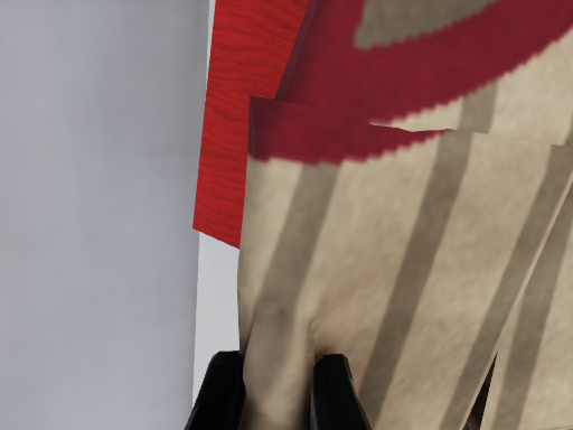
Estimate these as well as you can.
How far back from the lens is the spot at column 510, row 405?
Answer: 17.0 centimetres
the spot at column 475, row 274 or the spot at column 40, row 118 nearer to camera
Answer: the spot at column 475, row 274
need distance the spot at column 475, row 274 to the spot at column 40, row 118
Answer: 28.4 centimetres
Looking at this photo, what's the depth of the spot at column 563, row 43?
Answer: 13.6 centimetres
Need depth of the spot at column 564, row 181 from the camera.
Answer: 14.4 centimetres
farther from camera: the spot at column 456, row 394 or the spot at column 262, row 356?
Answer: the spot at column 456, row 394
